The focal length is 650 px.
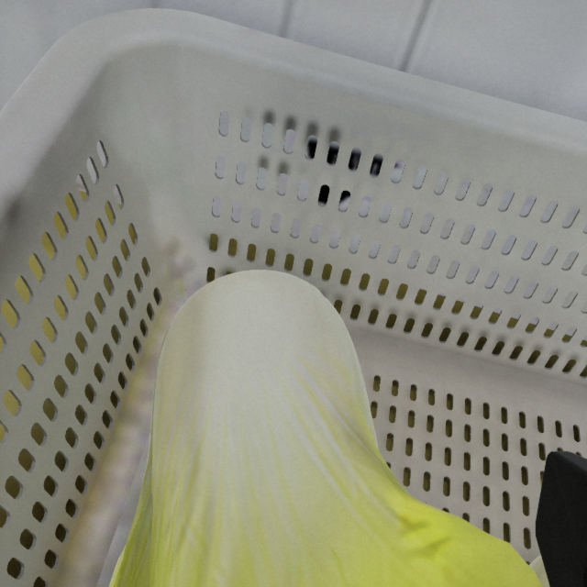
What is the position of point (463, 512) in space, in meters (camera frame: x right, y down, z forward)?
(0.061, 0.078, 0.235)

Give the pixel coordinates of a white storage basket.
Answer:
(165, 160)

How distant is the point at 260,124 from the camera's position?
0.695 feet

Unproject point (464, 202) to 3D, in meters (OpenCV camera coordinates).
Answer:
(0.057, -0.030, 0.219)

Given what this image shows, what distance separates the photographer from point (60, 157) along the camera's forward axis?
0.17 m

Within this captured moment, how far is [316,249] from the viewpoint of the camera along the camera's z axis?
24.3 cm

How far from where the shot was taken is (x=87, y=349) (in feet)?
0.66

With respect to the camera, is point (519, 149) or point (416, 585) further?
point (519, 149)

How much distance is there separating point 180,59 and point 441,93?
0.08 meters

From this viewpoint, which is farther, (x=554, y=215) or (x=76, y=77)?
(x=554, y=215)

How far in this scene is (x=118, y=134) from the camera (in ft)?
0.67

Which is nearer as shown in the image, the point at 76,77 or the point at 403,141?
the point at 76,77

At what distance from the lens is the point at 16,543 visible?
0.566ft

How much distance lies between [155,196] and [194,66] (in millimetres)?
49

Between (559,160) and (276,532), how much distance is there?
0.461 ft

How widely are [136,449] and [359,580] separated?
0.11 metres

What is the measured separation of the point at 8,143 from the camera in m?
0.16

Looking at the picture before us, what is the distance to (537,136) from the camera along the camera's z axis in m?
0.20
